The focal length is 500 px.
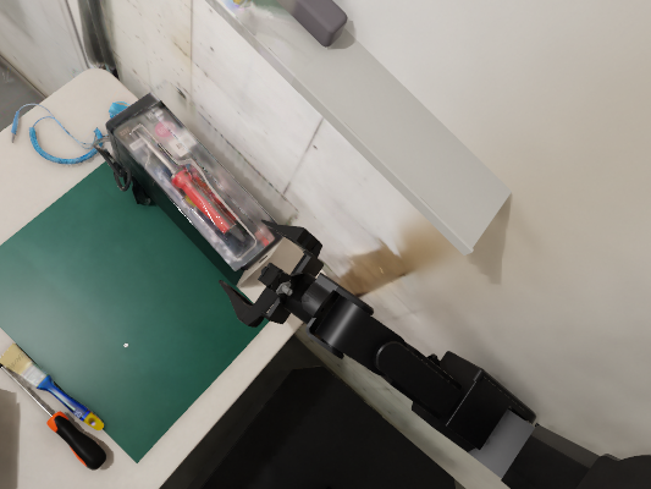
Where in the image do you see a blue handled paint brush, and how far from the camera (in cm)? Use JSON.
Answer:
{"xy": [22, 366], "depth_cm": 74.4}

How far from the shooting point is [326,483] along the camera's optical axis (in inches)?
51.88

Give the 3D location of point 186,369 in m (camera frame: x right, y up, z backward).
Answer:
(-0.229, -0.206, -0.812)

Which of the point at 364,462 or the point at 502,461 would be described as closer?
the point at 502,461

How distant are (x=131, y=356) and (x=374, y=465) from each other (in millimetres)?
832

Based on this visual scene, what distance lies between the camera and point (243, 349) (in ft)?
2.766

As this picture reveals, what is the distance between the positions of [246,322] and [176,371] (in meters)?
0.247

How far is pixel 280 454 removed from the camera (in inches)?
51.41

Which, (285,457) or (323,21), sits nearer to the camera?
(323,21)

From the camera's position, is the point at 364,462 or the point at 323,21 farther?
the point at 364,462

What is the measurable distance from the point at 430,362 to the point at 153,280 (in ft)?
1.544

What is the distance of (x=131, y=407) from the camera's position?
0.777 m

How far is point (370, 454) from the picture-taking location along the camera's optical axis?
53.74 inches

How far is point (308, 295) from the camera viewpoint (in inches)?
24.53

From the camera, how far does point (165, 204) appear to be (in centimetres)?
80.5

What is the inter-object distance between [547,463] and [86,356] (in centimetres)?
66.3

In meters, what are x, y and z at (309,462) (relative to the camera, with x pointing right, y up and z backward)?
(-0.043, -0.577, -1.319)

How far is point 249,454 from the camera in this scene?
128.7 centimetres
